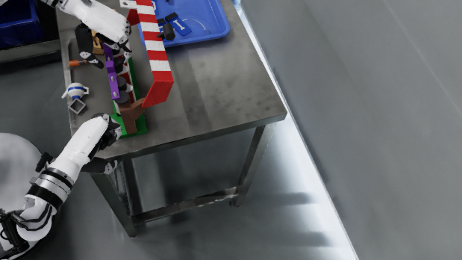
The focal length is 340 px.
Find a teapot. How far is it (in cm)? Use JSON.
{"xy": [79, 90], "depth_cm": 85.8}
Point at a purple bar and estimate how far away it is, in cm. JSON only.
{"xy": [110, 66], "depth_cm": 73.7}
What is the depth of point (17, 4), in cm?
182.0
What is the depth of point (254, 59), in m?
0.97
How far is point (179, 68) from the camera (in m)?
0.94
